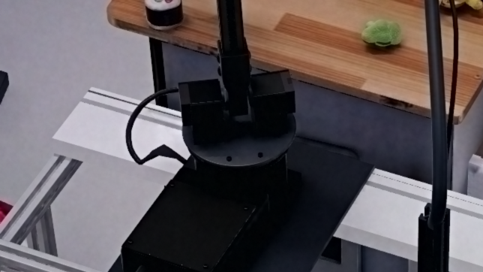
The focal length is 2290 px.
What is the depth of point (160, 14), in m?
2.290
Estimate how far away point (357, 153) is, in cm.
233.3
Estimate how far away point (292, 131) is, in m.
2.058
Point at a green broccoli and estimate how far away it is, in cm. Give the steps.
Position in the image: (375, 32)
Opposite edges: (362, 32), (400, 35)
Span in the image = √((400 - 362)² + (35 - 32)²) = 38 px
Physical span ≈ 3.9 cm
Distance from the camera = focal length · physical span / span in the image = 2290 · 3.9 / 38 = 235.0 cm
